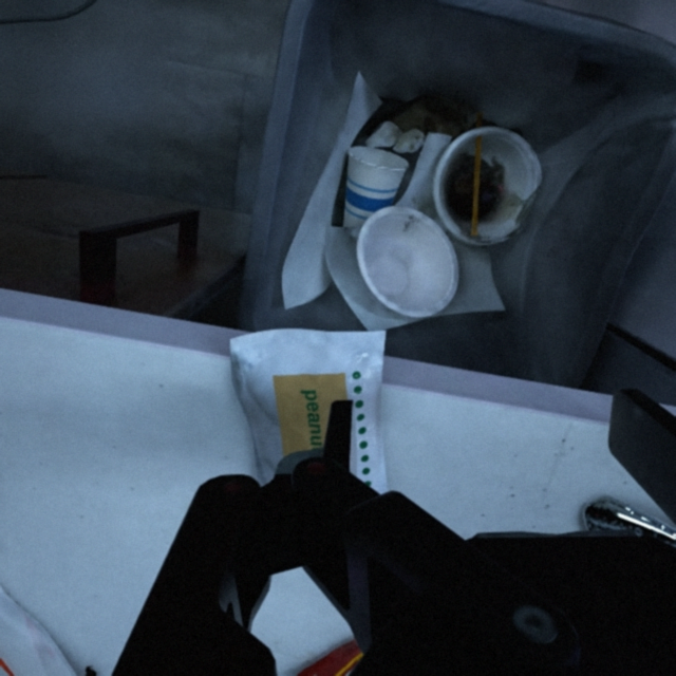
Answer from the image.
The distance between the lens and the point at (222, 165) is 102.3cm.
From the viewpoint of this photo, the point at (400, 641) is 7.3cm away.
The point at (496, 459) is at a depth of 23.5cm.
